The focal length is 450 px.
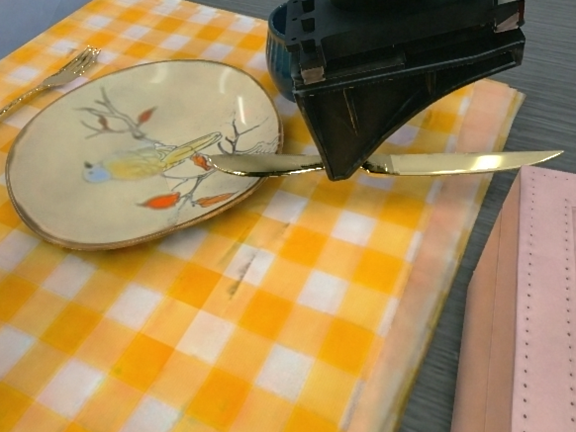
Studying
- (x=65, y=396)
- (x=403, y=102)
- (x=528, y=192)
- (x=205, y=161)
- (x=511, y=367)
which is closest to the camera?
(x=511, y=367)

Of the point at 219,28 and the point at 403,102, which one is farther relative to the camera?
the point at 219,28

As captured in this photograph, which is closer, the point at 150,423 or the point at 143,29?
the point at 150,423

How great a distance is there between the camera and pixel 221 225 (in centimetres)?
31.4

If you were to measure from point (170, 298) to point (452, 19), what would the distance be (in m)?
0.21

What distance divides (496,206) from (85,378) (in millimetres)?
278

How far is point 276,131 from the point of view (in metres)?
0.34

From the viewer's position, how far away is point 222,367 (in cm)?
25.3

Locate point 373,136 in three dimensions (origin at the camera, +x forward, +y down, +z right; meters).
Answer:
(0.246, -0.043, 0.047)

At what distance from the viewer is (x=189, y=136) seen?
0.36 metres

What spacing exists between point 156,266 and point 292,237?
0.291ft

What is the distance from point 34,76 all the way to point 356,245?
1.168 feet

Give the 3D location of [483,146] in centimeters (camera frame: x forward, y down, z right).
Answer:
(34.5, -5.4, 15.3)

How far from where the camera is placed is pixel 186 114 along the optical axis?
38.4 cm

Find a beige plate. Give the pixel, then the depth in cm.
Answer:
(160, 136), 36.8 cm

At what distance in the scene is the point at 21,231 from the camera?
1.063 ft

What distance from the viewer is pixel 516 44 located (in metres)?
0.18

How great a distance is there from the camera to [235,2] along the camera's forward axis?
0.52 meters
